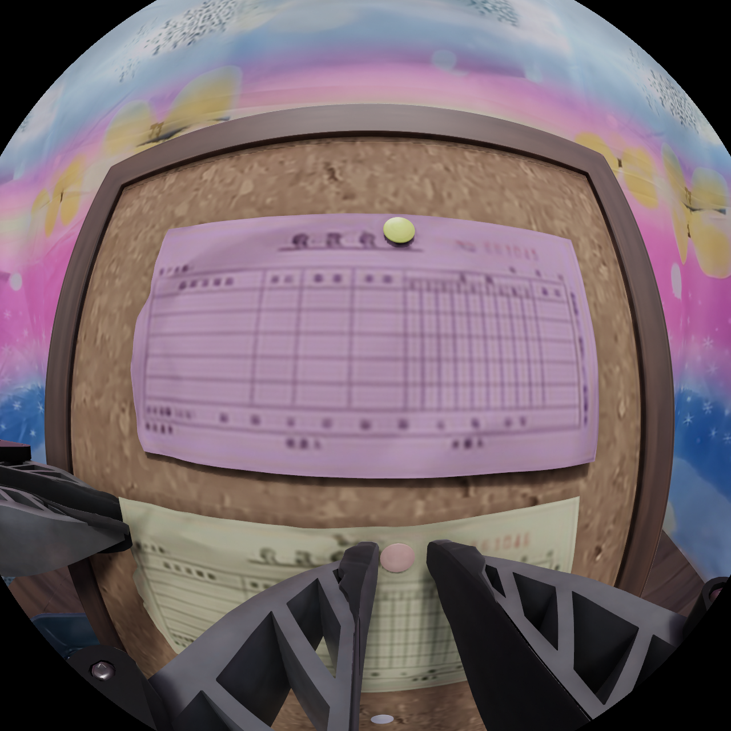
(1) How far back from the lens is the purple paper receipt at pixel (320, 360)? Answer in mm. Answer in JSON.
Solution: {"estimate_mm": 83}
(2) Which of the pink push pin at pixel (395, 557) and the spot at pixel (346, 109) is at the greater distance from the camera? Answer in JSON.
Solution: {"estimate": "spot at pixel (346, 109)"}
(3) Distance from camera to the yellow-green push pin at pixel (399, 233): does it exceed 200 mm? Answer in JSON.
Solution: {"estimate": false}
